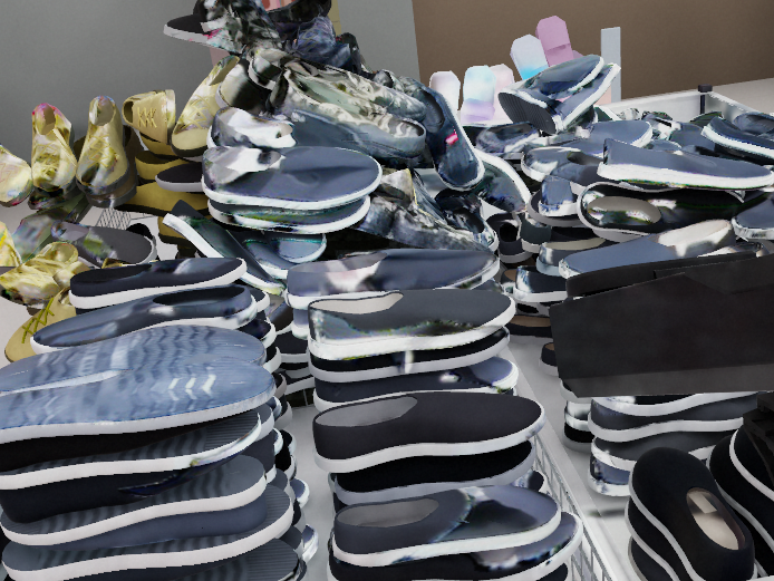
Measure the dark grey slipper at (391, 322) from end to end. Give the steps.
Actual size ≈ 25.6 cm
Edges: (308, 332), (515, 309)
Size in pixels = sqrt((515 - 308)^2 + (332 - 309)^2) = 208 px
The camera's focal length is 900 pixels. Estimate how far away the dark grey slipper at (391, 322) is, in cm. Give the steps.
Depth = focal length * actual size / size in pixels = 900 * 25.6 / 208 = 110.8 cm
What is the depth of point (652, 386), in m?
0.670
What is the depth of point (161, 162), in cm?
180.5
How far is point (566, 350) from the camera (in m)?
0.760
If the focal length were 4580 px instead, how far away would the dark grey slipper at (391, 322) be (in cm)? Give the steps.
Depth = focal length * actual size / size in pixels = 4580 * 25.6 / 208 = 563.7 cm
